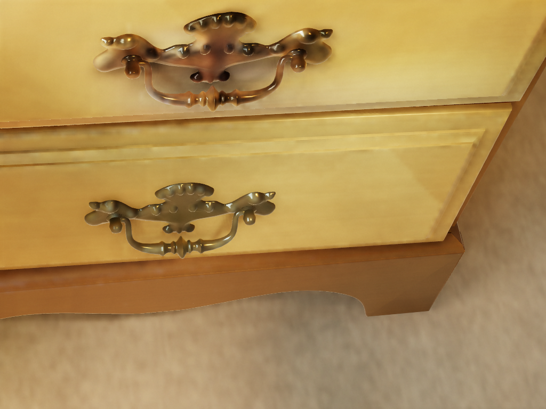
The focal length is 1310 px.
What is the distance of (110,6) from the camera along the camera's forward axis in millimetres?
565

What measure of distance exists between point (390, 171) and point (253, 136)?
0.292 ft

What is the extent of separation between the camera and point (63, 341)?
0.88 meters

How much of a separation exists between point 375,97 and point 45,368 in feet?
1.09

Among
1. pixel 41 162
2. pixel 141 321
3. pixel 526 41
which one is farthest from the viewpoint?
pixel 141 321

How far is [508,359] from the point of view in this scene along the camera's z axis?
36.42 inches

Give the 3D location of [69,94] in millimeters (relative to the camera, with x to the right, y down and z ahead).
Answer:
(-97, -52, 622)

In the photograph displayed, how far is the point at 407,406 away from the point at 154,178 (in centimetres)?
28.6

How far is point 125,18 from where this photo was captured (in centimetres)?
57.5

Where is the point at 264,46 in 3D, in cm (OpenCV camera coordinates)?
(-0.4, -7.3, 60.9)

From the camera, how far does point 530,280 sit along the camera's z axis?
3.146 ft

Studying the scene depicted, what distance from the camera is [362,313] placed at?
0.93 metres

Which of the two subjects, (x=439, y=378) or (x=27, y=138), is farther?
(x=439, y=378)

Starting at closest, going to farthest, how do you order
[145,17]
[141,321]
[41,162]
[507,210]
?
1. [145,17]
2. [41,162]
3. [141,321]
4. [507,210]

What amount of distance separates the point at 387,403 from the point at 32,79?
0.40m

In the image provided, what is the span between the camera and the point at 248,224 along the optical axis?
2.452ft

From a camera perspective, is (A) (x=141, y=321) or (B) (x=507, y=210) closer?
(A) (x=141, y=321)

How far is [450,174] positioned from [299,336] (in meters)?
0.21

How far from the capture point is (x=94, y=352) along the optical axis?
34.75 inches

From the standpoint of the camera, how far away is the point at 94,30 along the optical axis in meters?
0.58

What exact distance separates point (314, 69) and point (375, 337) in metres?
0.33

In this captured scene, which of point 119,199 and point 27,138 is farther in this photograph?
point 119,199

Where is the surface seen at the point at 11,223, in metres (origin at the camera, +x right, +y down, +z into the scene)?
(-0.145, 0.011, 0.730)
